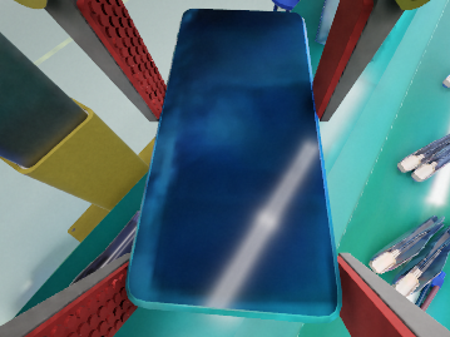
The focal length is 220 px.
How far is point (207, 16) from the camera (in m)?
0.141
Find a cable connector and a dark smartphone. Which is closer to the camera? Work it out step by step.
Cable connector: pixel (414, 241), depth ≈ 31.6 cm
Dark smartphone: pixel (275, 241), depth ≈ 8.7 cm
Depths: 8.7 < 31.6
Closer: dark smartphone
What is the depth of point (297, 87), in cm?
11.8
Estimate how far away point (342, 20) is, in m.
0.078
